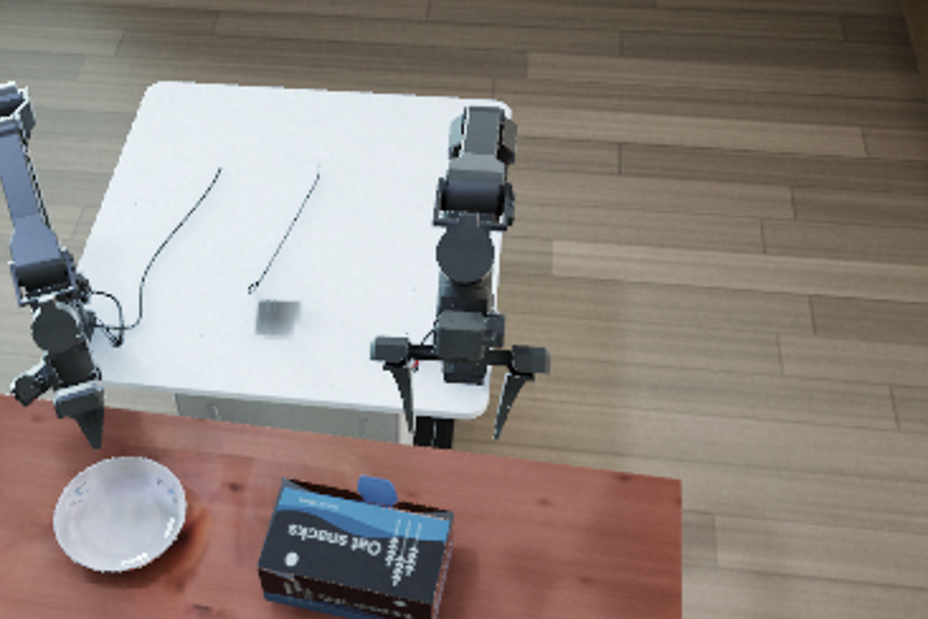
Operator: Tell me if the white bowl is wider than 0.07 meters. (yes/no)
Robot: yes
